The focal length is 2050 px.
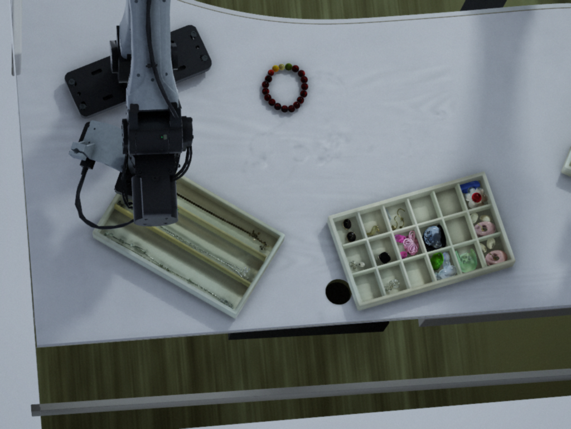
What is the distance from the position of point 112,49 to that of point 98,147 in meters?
0.138

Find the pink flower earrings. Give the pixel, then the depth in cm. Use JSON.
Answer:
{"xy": [408, 247], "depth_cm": 283.5}

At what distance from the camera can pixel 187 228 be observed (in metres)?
2.823

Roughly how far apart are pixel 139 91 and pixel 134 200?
16.0 cm

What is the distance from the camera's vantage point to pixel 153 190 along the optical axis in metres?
2.566

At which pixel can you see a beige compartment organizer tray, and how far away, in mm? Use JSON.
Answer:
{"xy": [421, 210], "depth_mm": 2865}

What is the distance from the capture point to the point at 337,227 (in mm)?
2846

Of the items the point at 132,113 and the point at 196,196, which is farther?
the point at 196,196

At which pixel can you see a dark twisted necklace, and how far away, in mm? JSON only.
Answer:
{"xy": [252, 234], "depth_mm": 2827}

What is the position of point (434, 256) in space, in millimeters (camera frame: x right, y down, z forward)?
(206, 58, 2839)

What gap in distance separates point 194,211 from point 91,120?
0.695 feet

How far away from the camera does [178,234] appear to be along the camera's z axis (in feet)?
9.251

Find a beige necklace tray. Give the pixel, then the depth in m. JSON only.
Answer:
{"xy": [233, 246], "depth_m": 2.823}

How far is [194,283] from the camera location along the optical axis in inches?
110.32

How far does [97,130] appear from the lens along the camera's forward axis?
2.706m

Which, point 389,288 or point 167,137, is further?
point 389,288

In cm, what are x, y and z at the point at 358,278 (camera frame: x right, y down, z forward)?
(10.1, 8.8, 282.9)

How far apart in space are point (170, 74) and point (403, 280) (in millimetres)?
519

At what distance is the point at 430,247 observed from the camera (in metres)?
2.848

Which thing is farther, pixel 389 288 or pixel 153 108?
pixel 389 288

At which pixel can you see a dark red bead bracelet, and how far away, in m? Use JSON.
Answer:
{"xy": [269, 77], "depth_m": 2.887}

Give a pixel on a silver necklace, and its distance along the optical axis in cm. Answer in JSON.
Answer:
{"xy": [106, 233], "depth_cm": 280.6}

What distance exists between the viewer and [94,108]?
283.5cm
